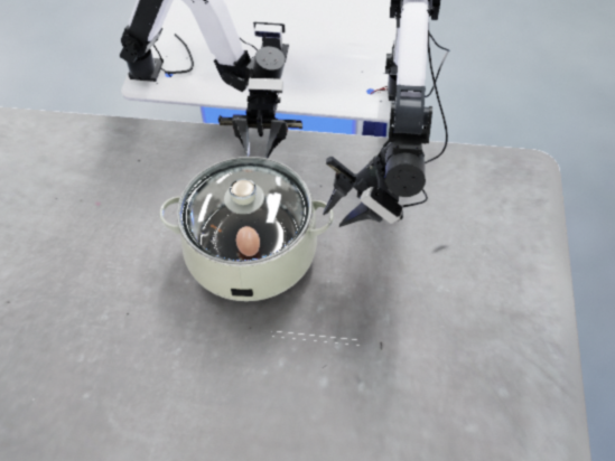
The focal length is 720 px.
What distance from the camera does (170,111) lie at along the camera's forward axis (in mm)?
2660

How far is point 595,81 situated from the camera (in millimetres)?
2726

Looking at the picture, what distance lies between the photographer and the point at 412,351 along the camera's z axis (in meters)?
1.25

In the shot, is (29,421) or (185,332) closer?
(29,421)

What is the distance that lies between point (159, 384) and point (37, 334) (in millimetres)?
246

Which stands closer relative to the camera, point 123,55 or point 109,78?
point 123,55

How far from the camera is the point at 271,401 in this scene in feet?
3.95

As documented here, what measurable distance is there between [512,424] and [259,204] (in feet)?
1.79

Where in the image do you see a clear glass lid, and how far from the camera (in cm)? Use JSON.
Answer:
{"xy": [236, 210], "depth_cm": 122.7}

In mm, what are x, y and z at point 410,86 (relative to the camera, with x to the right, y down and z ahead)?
(160, -224, 1108)

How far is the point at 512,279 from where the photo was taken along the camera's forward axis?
1.33 m

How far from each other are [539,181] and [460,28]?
1.64m

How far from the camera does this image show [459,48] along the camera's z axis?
284.7 centimetres

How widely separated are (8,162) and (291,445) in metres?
0.85

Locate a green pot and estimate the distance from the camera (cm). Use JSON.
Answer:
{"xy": [277, 274], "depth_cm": 124.1}

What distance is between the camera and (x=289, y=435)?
3.837ft

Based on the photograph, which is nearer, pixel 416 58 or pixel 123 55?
pixel 416 58

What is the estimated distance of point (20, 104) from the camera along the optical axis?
8.831 ft

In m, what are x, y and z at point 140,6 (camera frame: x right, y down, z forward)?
(-0.339, -0.457, 1.440)
